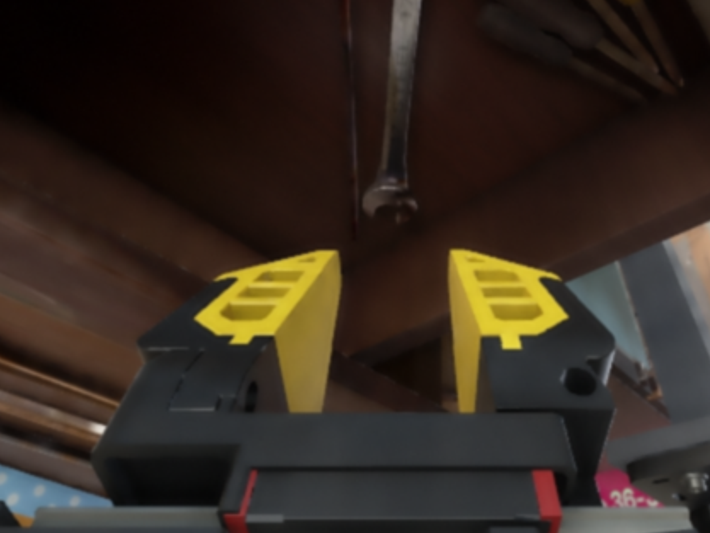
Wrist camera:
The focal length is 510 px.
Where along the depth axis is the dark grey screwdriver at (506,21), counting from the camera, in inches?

Looking through the camera, the dark grey screwdriver at (506,21) is about 9.0 in away.

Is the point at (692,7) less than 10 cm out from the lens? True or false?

False.

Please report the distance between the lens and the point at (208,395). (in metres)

From the viewpoint of this photo, the point at (208,395) is 0.088 m away.

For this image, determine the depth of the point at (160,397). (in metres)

From the lens, the point at (160,397) is about 0.089 m away.

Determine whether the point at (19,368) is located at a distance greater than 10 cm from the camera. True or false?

True.

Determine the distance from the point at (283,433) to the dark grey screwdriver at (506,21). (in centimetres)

The 3D distance between the point at (283,433) and the dark grey screwdriver at (506,21) comes to 22.3 cm.

